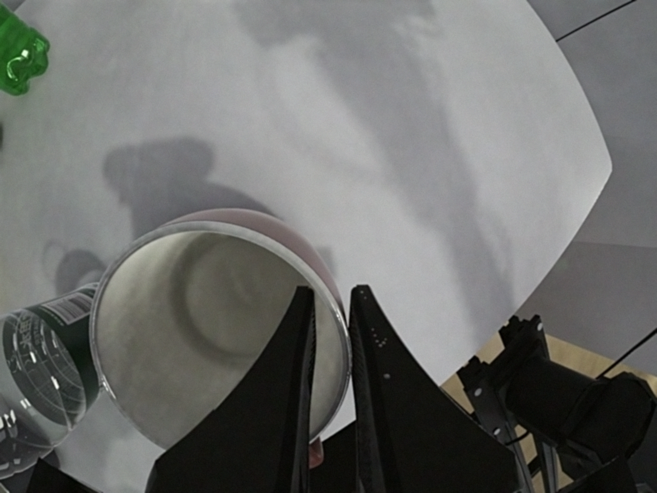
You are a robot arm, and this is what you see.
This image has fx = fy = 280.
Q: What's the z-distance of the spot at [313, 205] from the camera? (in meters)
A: around 0.17 meters
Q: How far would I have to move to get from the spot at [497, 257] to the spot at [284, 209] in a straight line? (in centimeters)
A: around 17 centimeters
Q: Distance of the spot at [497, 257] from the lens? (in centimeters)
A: around 20 centimeters
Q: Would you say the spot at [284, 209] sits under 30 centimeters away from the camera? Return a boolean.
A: true
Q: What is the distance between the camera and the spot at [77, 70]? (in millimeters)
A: around 131 millimeters
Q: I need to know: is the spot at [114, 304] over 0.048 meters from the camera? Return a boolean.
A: true
